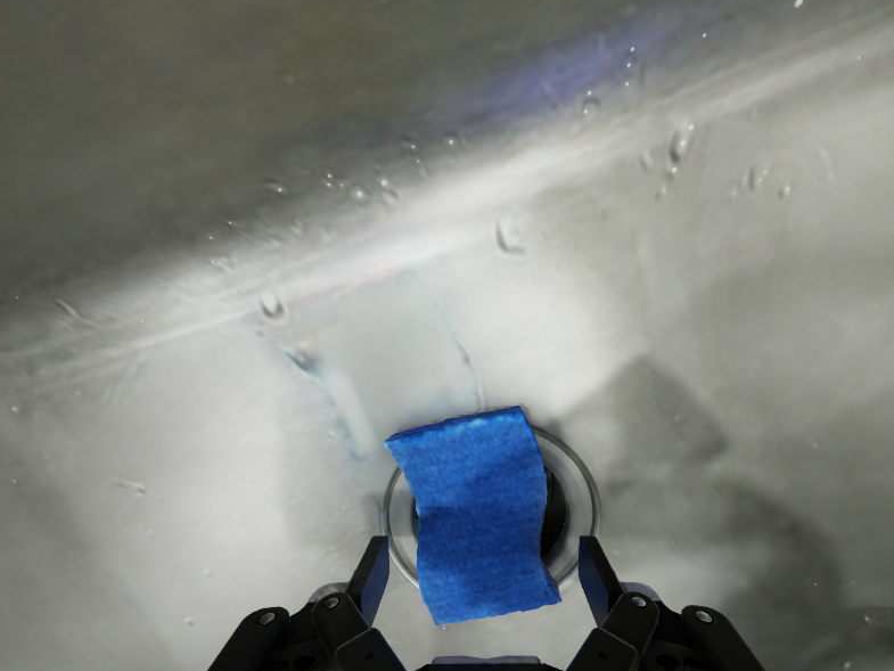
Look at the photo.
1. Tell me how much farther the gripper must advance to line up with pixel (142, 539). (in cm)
About 1.3 centimetres.
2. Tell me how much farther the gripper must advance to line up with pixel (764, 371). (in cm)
About 0.5 centimetres.
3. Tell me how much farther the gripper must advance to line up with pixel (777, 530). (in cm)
About 1.3 centimetres.
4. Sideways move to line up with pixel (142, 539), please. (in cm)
Estimate: 18.5 centimetres left.
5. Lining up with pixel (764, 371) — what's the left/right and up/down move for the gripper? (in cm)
13.4 centimetres right and 8.2 centimetres up, then it's aligned.
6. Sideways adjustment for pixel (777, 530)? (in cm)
From here, 15.8 centimetres right.
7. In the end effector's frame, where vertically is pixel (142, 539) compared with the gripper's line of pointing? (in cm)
Roughly 1.0 centimetres down.
